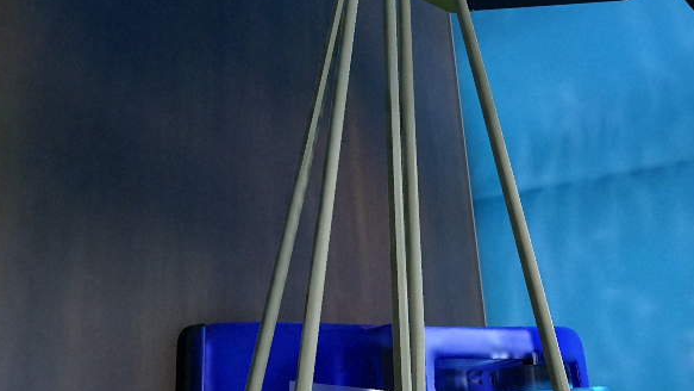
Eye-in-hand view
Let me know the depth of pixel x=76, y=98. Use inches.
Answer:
6.9
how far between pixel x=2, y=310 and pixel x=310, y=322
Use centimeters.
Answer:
9.3
